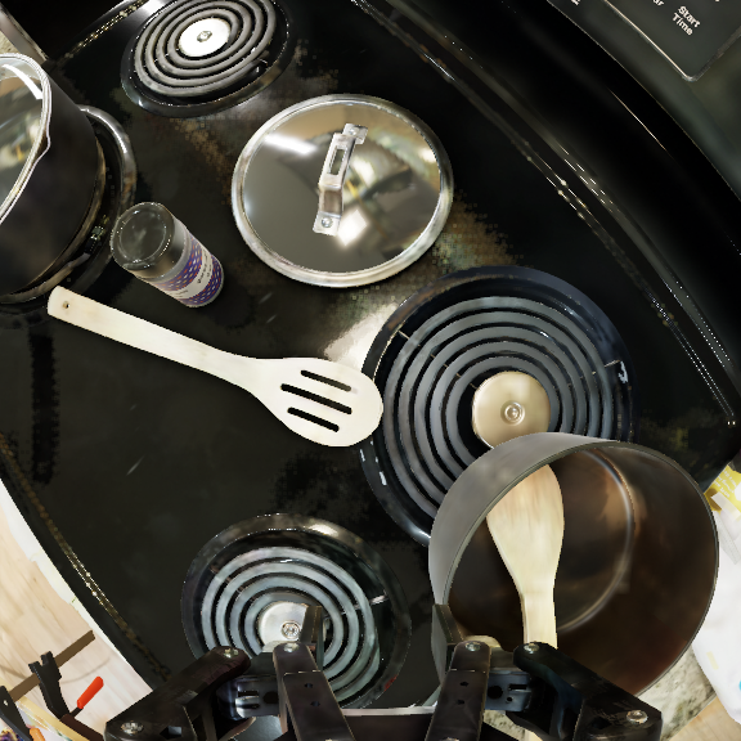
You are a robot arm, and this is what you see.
### Is the shiny pot lid at (317, 219) less than 60 cm from where the fingers end? Write 1 for yes and 0 for no.
1

### Give the lateral move that would center the gripper on the black pot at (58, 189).
left by 24.2 cm

### Which way should the end effector shift to line up with the purple spice jar at (202, 281), left or right?
left

### Need to align with the slotted wooden spatula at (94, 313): what's my horizontal and vertical correction?
left by 22.9 cm / up by 16.1 cm

### Calculate the end-effector-frame translation, excluding approach, that aligns the gripper with point (396, 109).
right by 2.2 cm / up by 33.2 cm

### Is the purple spice jar at (202, 281) still farther away than 6 cm along the line the tool tip is pointing? Write 1 for yes and 0 for no.
1

### How far forward along the gripper's axis does the slotted wooden spatula sit relative to the gripper's fingertips?
approx. 18.1 cm

### What is point (279, 264)'s position relative to the fingertips, in the tool frame?
left by 7.0 cm / up by 19.4 cm / forward by 17.8 cm

